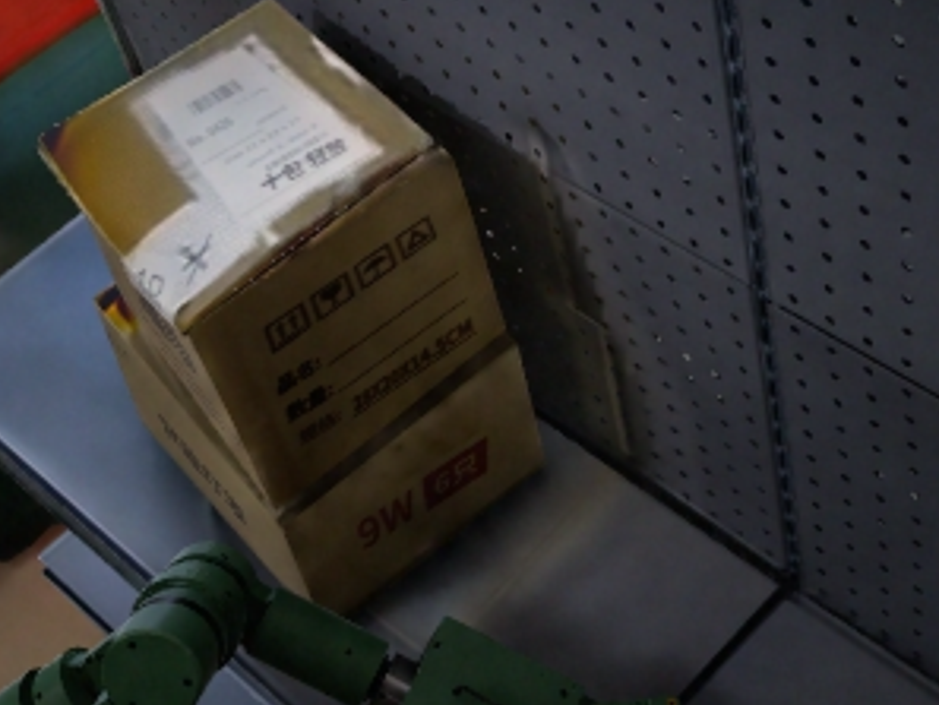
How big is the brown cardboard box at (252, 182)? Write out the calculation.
Physical size ≈ 26.7 cm
Endpoints: (165, 60), (413, 404)
Size in pixels = √((413 − 165)² + (404 − 60)²) = 424 px
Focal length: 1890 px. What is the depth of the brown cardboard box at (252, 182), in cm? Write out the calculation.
Depth = focal length × physical size ÷ size in pixels = 1890 × 26.7 ÷ 424 = 119.0 cm
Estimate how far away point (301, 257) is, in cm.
106.7
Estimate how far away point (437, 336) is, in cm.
118.8
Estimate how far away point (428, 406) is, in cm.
121.4
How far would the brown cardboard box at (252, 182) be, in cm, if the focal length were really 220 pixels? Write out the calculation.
Depth = focal length × physical size ÷ size in pixels = 220 × 26.7 ÷ 424 = 13.9 cm
